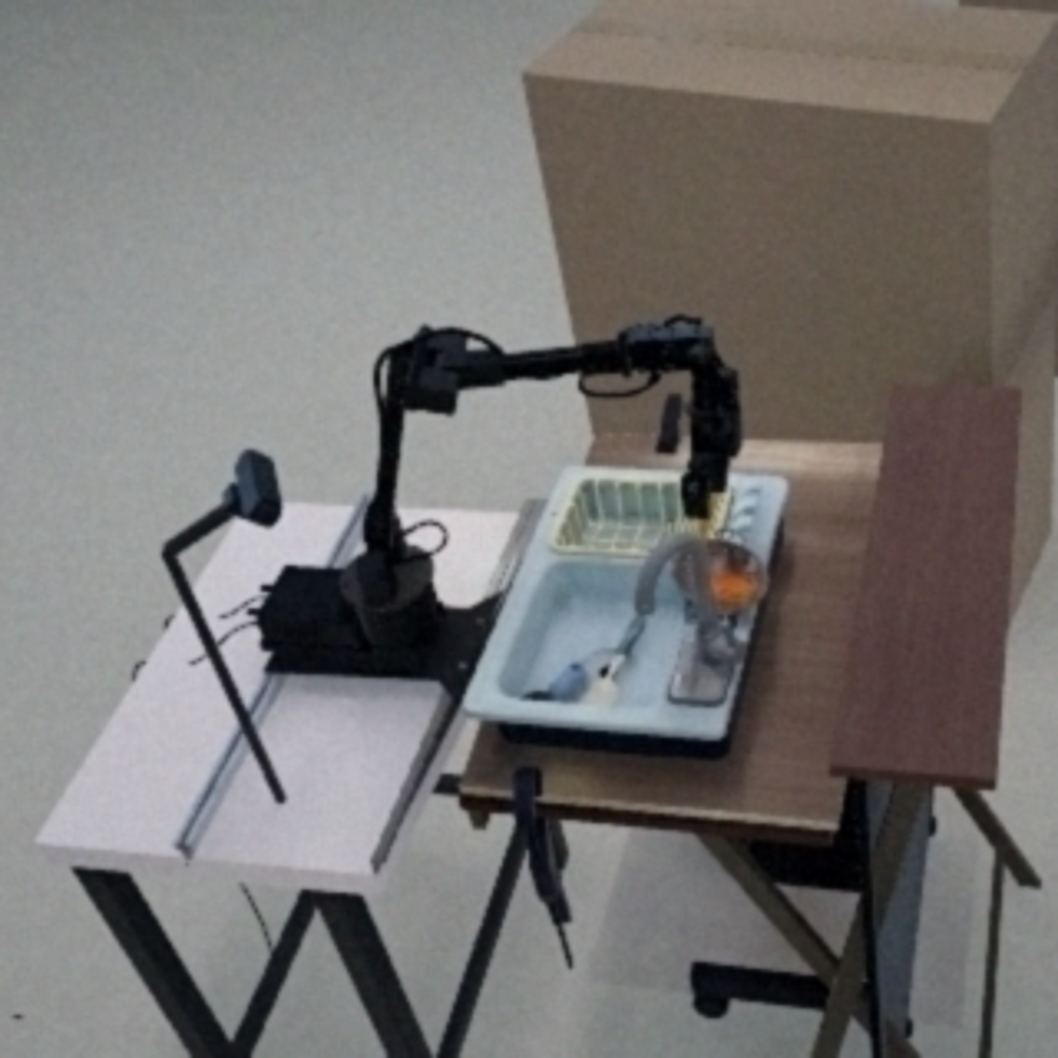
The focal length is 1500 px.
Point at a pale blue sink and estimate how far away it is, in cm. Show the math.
Position in the image: (537, 623)
Edge pixels: (516, 577), (760, 638)
Size in the image = sqrt((760 - 516)^2 + (638 - 577)^2) = 252 px
Actual size: about 27.5 cm
Depth = focal length * actual size / size in the image = 1500 * 27.5 / 252 = 163.7 cm
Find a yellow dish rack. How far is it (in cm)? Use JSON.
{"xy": [705, 530], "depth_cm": 167.2}
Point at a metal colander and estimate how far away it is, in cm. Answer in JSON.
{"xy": [738, 553], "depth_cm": 158.3}
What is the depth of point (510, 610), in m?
1.590
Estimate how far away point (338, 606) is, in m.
1.669
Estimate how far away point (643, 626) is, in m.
1.625
